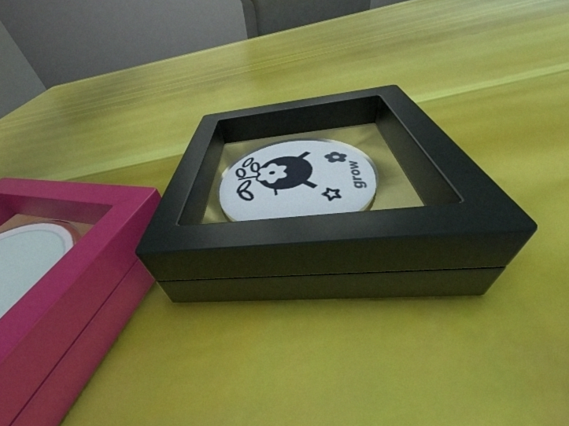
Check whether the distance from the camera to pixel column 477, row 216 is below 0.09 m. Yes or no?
yes
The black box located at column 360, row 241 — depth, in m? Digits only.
0.045
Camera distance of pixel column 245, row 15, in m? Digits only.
0.456
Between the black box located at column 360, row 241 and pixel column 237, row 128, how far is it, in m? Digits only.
0.066
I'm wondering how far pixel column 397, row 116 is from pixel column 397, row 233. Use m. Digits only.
0.044
